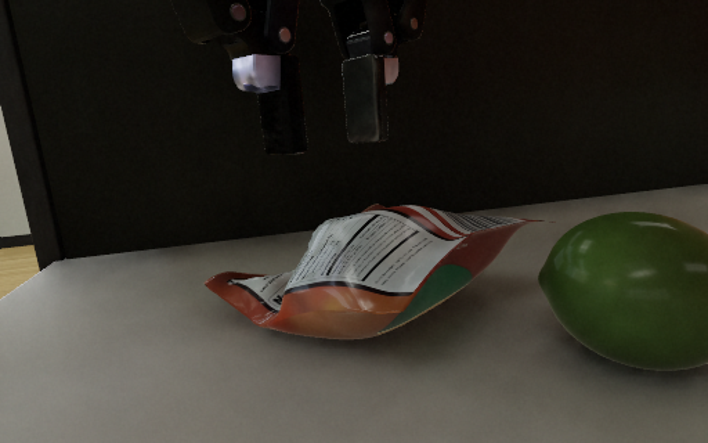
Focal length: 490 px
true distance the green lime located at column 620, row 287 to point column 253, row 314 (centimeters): 16.1
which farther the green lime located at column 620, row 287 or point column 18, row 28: point column 18, row 28
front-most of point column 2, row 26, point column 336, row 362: point column 336, row 362
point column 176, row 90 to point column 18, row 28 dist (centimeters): 11.4
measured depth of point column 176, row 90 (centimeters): 38.0
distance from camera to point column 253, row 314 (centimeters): 24.2
